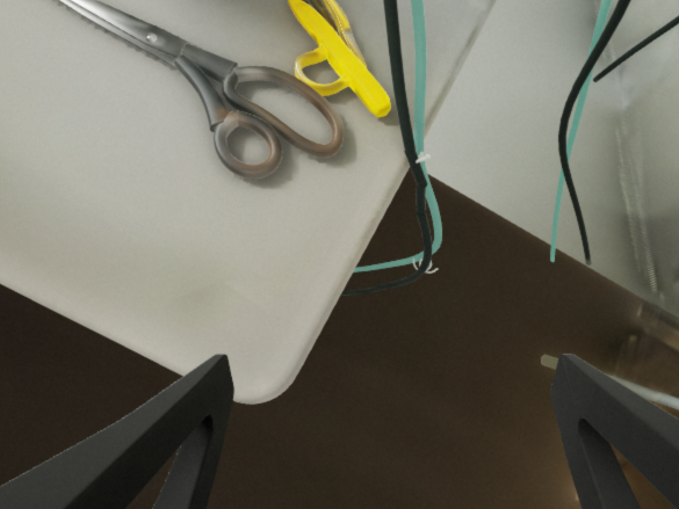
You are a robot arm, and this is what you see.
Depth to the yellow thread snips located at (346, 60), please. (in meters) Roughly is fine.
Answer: 0.30
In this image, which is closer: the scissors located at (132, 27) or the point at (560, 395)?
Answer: point at (560, 395)
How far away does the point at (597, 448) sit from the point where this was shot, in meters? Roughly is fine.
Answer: 0.09
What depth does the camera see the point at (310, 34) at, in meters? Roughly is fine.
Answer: 0.31
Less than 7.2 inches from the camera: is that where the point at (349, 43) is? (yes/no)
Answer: no
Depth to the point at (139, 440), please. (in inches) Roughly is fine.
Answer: 3
